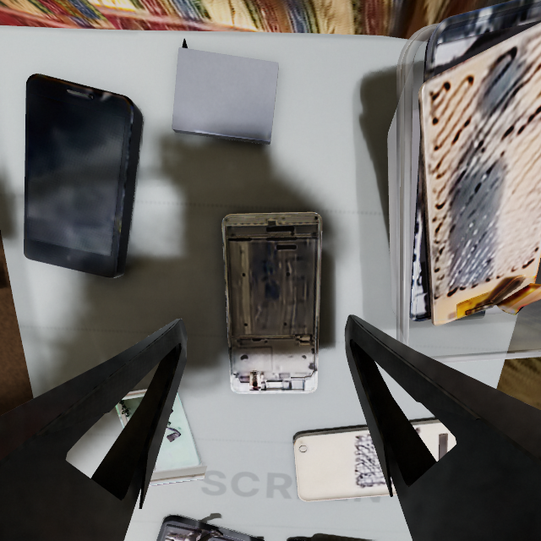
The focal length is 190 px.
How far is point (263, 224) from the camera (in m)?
0.123
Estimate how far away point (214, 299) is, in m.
0.138
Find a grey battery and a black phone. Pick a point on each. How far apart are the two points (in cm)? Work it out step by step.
Grey battery: pixel (232, 95), depth ≈ 11.1 cm
Black phone: pixel (69, 126), depth ≈ 10.8 cm
Offset in the image plane ≈ 9.5 cm
Depth offset = 11.1 - 10.8 = 0.3 cm
Straight-line distance = √(offset in the image plane² + depth offset²) = √(9.5² + 0.3²) = 9.5 cm
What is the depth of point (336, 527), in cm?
17.7
